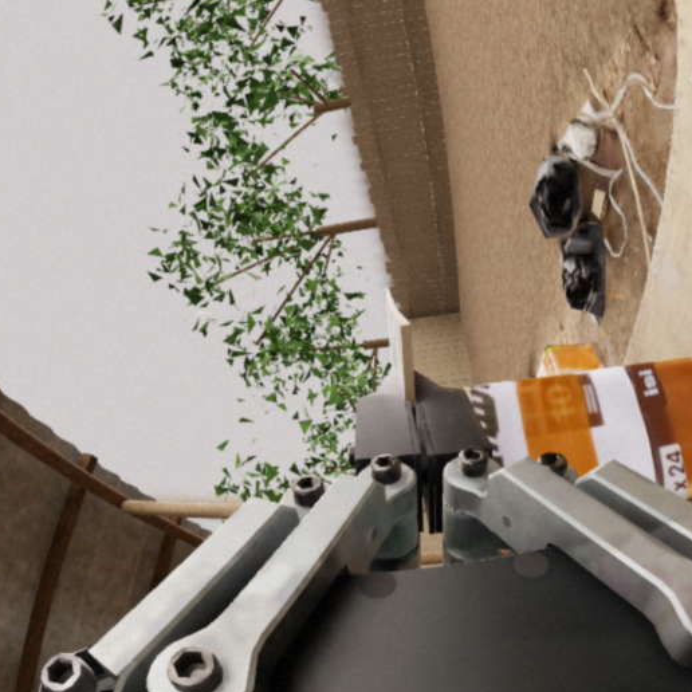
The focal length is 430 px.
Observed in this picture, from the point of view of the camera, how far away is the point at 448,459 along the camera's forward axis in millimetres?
77

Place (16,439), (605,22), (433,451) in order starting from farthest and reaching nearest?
(16,439) > (605,22) > (433,451)

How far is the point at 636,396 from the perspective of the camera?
22.9cm

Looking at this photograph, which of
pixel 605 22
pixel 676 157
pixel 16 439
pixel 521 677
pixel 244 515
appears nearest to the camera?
pixel 521 677

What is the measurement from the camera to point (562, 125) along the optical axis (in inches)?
47.53

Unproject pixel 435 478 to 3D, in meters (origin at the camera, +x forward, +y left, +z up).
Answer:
(0.079, -0.017, -0.025)

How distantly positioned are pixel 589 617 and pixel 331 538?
0.032 meters

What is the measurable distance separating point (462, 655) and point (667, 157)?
39.86 inches

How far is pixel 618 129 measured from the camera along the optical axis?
832 millimetres

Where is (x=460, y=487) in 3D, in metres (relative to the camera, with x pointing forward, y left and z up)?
(0.065, -0.018, -0.023)

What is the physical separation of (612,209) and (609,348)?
40.7 cm

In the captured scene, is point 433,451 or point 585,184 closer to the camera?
point 433,451

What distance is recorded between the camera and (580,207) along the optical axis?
1.222 metres

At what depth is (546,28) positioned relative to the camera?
1.141 m

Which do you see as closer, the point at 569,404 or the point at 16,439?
the point at 569,404

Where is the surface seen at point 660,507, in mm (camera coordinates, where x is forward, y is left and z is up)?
(42, -39, -20)

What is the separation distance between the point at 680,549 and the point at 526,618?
0.070ft

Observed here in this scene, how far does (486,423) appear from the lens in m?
0.248

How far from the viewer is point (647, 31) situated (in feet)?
1.870

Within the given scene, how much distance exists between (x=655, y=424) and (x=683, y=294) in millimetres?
273

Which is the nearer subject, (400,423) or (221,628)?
(221,628)

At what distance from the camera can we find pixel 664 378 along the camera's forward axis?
0.227m

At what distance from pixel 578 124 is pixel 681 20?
89.5cm
